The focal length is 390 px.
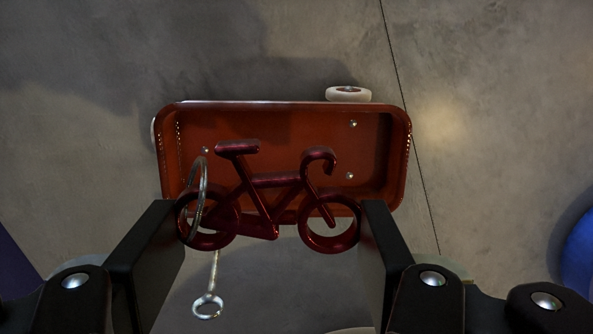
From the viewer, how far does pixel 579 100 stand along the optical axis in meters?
0.19

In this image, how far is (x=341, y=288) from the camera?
0.768 ft

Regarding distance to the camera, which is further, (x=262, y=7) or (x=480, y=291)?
(x=262, y=7)

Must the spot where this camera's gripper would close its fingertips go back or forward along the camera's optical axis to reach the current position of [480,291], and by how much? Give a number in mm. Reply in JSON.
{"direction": "back", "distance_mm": 45}

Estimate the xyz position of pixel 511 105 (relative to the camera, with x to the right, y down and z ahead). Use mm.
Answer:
(107, -31, 194)

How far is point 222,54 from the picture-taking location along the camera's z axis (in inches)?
7.10

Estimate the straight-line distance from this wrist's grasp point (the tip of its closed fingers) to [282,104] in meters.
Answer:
0.05

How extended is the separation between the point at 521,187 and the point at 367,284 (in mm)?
150

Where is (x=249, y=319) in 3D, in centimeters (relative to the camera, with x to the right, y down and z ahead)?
(-2.9, 9.5, 24.1)

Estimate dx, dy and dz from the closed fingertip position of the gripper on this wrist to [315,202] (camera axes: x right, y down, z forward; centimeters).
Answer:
(1.4, -0.7, -1.2)

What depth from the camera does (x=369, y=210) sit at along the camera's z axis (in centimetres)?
10.9

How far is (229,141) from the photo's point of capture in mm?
111

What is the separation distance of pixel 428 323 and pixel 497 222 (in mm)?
181

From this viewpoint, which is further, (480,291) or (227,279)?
(227,279)

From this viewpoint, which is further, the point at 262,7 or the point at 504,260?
the point at 504,260

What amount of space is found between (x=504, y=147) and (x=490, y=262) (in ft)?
0.24

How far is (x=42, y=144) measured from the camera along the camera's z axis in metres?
0.19

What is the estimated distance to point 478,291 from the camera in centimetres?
8.0

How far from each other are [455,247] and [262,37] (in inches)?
6.22

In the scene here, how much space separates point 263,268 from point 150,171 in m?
0.08

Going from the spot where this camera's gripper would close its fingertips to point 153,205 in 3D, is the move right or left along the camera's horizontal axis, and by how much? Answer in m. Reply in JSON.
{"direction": "left", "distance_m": 0.033}

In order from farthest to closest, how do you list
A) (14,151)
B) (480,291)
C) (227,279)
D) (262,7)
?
(227,279), (14,151), (262,7), (480,291)

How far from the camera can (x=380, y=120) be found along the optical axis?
0.17 metres

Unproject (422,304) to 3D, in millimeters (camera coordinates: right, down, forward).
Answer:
(22, 24, 68)

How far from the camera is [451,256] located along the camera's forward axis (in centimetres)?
22.8

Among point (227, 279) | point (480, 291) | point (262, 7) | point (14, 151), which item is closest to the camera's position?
point (480, 291)

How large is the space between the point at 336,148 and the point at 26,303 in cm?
12.5
